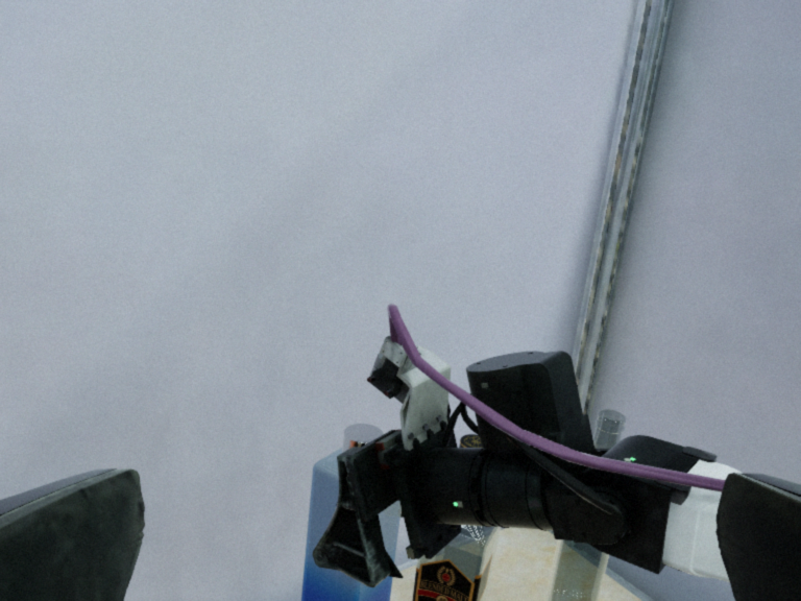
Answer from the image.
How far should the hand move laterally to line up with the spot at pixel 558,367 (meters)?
Right by 0.102 meters.

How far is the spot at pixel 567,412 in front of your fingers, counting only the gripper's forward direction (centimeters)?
29.8 centimeters.

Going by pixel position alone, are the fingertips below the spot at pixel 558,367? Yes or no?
Yes.

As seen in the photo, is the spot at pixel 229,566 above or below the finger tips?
Below.

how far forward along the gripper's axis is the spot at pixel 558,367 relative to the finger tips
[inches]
12.4 inches.

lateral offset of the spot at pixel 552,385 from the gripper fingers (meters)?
Right by 0.096 meters.

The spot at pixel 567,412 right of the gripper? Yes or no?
Yes.

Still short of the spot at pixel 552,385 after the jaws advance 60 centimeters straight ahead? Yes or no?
No.

